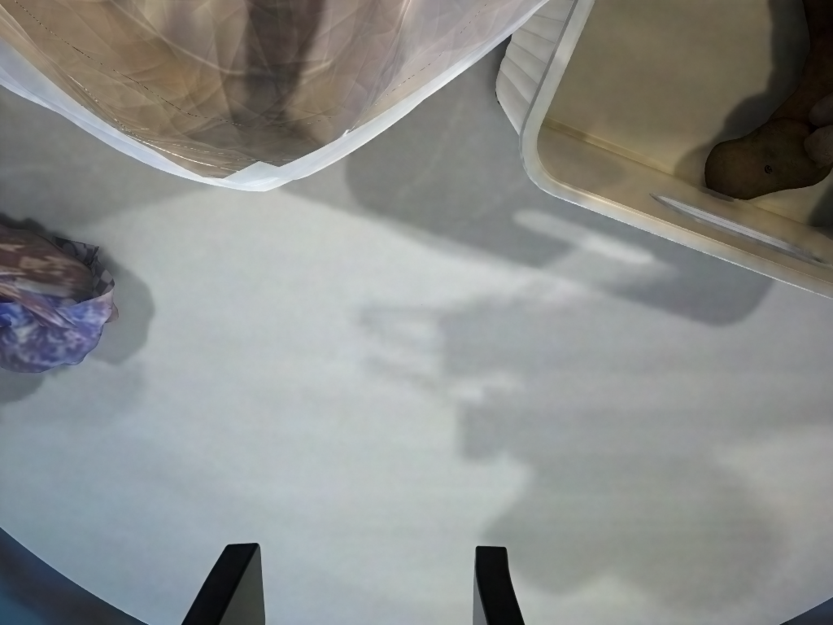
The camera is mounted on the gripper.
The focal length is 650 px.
wrist-cam fingertip alignment to point (631, 137) ... right 6.2 inches / up 4.4 inches
hand-frame displacement to point (562, 15) ... right 3.0 inches / up 6.2 inches / forward 7.2 inches
point (631, 137) axial distance ahead of gripper ... 12.8 inches
point (764, 93) offset from the gripper tips along pointing direction ... 12.6 inches
left-right and up-down from the gripper axis to point (764, 93) ... right 9.5 inches / up 5.5 inches
